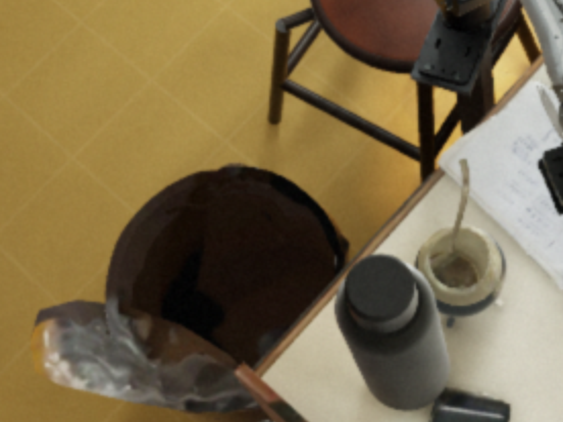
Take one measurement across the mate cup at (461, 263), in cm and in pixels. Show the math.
Real size ≈ 10.0 cm
Edges: (443, 228), (485, 309)
Apparent size = √((485 − 443)² + (309 − 228)²) = 91 px
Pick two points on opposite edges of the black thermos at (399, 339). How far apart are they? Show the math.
Real size ≈ 9.7 cm
Edges: (351, 352), (442, 328)
Apparent size = √((442 − 351)² + (352 − 328)²) = 94 px
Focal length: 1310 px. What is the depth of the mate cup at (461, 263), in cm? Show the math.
Distance from the camera = focal length × real size / apparent size = 1310 × 10.0 / 91 = 144.0 cm
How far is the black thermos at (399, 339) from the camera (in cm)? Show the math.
Distance from the camera = focal length × real size / apparent size = 1310 × 9.7 / 94 = 135.2 cm
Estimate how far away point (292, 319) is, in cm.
229.3
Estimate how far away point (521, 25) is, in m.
2.319
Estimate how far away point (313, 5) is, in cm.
208.9
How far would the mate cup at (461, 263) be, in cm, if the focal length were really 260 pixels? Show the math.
Distance from the camera = focal length × real size / apparent size = 260 × 10.0 / 91 = 28.6 cm
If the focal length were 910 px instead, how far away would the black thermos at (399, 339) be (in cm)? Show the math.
Distance from the camera = focal length × real size / apparent size = 910 × 9.7 / 94 = 93.9 cm
